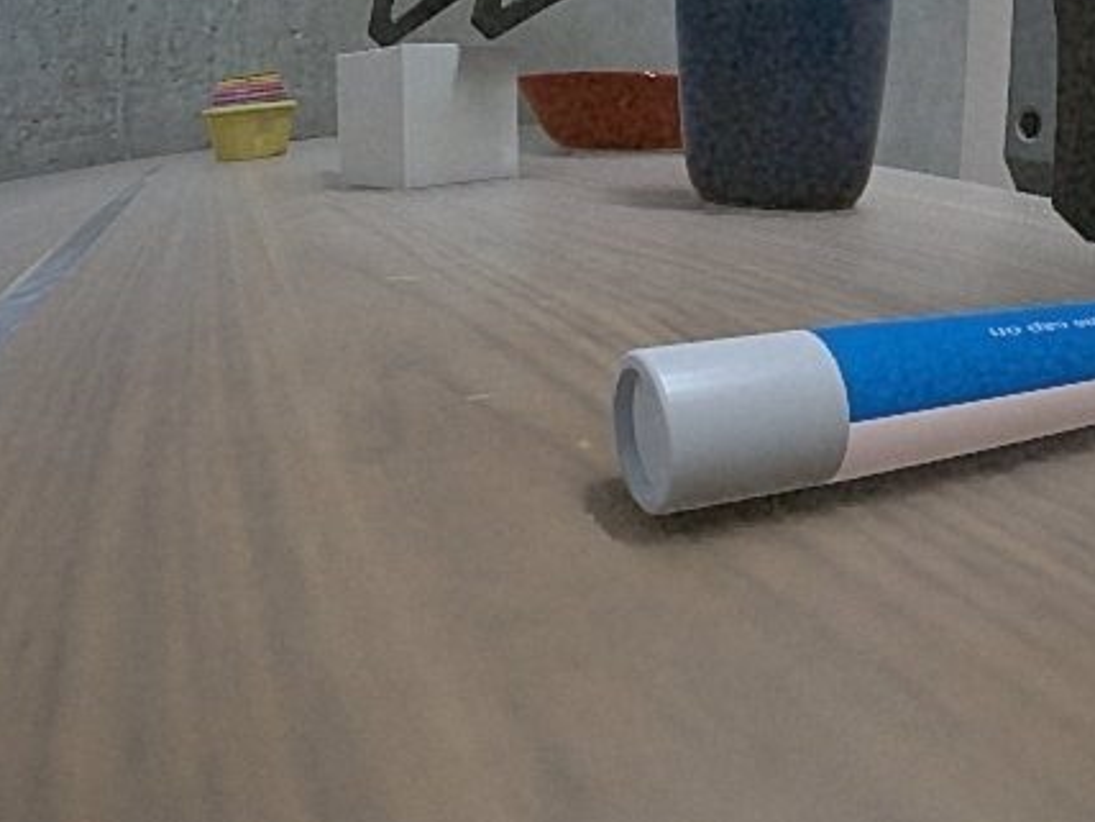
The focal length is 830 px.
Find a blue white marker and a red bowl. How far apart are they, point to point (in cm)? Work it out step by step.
Blue white marker: pixel (1032, 362), depth: about 9.1 cm
Red bowl: pixel (633, 108), depth: about 52.9 cm
Difference across the image: about 20.5 cm
Depth difference = 52.9 - 9.1 = 43.8 cm
Total distance = sqrt(difference across the image^2 + depth difference^2) = sqrt(20.5^2 + 43.8^2) = 48.4 cm
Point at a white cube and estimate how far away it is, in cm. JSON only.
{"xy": [431, 139], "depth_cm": 35.2}
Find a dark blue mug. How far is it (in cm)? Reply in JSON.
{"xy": [758, 72], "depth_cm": 26.8}
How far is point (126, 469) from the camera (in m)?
0.088
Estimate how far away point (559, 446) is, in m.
0.099
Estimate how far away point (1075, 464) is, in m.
0.097
